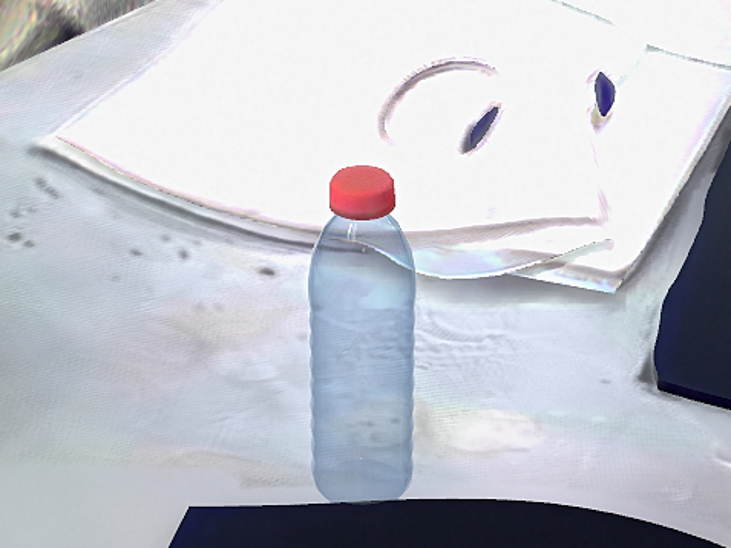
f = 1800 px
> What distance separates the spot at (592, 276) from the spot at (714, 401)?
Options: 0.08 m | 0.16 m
0.16 m
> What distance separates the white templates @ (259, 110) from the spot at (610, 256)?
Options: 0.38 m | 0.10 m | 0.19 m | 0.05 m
0.38 m
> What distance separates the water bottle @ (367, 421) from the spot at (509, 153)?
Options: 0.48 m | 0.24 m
0.48 m
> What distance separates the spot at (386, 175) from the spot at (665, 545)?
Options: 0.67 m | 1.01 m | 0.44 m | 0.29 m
0.29 m
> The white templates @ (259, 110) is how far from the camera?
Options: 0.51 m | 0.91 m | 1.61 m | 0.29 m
1.61 m
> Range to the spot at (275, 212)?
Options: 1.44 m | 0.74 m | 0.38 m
1.44 m
